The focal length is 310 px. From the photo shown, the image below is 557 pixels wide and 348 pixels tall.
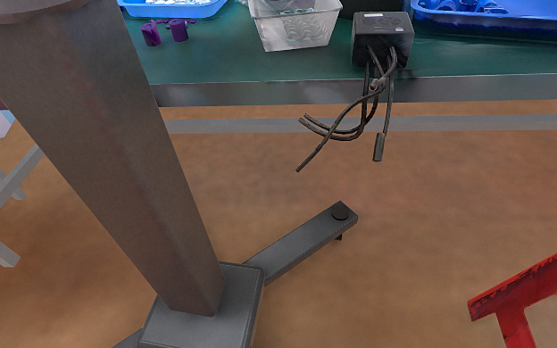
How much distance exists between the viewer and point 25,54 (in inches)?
10.66

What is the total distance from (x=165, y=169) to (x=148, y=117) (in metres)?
0.082

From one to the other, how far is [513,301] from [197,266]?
0.741 m

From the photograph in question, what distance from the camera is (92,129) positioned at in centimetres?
32.6

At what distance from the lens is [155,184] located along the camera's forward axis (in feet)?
1.370

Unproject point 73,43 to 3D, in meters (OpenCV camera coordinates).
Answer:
(-0.178, -0.113, 0.268)

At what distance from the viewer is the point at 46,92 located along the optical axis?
29.8 cm

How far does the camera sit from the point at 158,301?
2.658 feet

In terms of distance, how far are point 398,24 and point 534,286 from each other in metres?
0.659

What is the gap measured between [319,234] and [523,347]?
1.747 feet

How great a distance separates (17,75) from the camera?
0.949 ft

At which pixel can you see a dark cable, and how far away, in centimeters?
[352, 138], 44.3 centimeters

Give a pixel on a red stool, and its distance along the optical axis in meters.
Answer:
(511,295), 0.761 meters

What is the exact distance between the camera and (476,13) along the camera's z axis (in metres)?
0.476

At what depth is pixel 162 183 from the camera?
43.6 cm

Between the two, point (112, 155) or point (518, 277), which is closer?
point (112, 155)

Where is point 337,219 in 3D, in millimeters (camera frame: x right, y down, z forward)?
(185, 144, 987)

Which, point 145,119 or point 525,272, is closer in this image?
point 145,119
